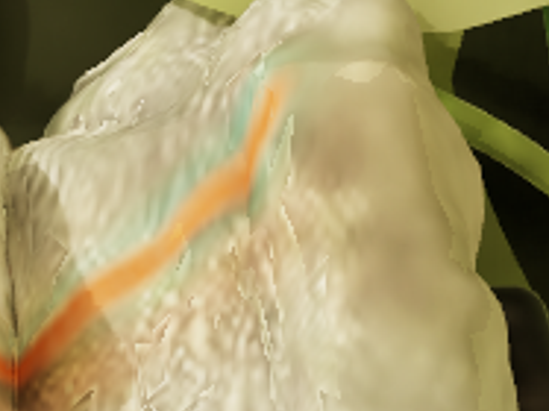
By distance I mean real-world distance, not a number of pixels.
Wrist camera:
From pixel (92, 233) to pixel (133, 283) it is 4 mm.
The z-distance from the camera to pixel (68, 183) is 100 mm.
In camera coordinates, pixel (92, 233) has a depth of 96 mm.
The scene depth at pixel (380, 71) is 95 mm.
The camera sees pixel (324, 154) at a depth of 90 mm.
